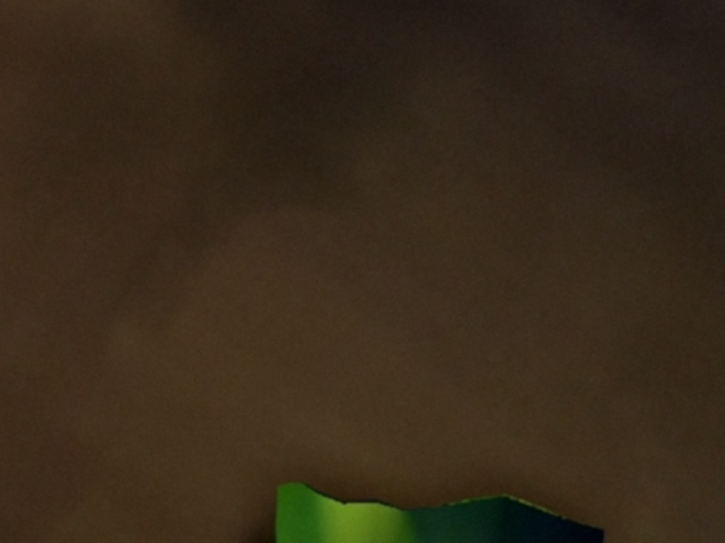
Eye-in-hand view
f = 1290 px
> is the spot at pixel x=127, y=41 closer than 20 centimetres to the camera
Yes.
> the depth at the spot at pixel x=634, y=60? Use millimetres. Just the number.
115
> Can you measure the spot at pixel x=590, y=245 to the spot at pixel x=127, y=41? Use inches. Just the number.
1.7
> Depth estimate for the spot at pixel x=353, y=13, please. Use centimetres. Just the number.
11.5
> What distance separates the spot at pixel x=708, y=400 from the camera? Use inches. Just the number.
4.6
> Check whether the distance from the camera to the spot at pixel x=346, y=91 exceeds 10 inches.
No.
